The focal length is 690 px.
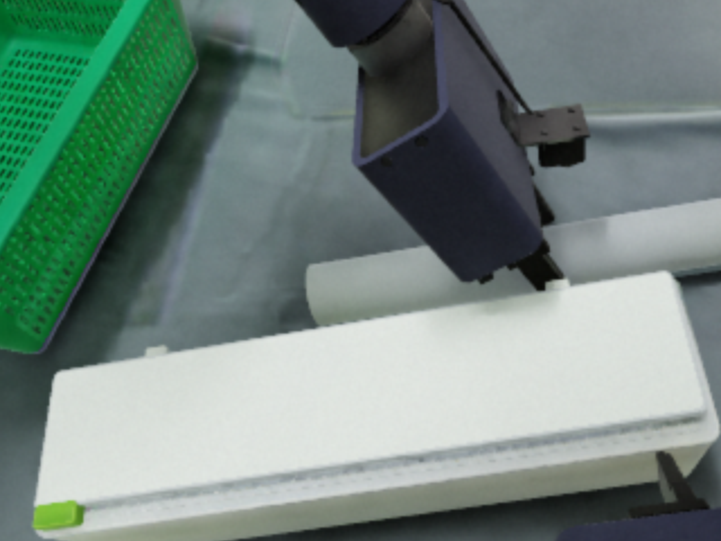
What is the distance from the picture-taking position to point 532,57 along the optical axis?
52.9 cm

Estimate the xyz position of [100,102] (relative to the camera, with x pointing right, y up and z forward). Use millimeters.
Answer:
(-165, 106, 500)

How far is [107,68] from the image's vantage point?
0.476 metres

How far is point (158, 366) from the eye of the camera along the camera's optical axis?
0.388 metres

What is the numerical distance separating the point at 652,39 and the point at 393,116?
31.4cm

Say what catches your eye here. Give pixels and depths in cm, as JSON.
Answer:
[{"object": "white wrap dispenser box", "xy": [323, 454], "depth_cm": 33.6}]

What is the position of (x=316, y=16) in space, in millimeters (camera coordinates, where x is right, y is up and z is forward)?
(-15, 103, 305)

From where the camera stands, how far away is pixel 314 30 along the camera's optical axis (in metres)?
0.604

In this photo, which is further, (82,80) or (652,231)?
(82,80)

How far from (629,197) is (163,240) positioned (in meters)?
0.334

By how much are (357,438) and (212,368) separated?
91mm

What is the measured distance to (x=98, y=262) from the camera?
1.791 ft

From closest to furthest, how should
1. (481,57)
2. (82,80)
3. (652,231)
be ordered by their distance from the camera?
(481,57) → (652,231) → (82,80)

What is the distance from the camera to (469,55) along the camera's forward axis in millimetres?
339

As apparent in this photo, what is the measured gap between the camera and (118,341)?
1.660ft

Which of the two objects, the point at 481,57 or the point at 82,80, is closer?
the point at 481,57

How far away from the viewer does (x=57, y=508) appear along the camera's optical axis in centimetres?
36.1

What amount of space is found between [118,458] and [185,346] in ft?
0.429
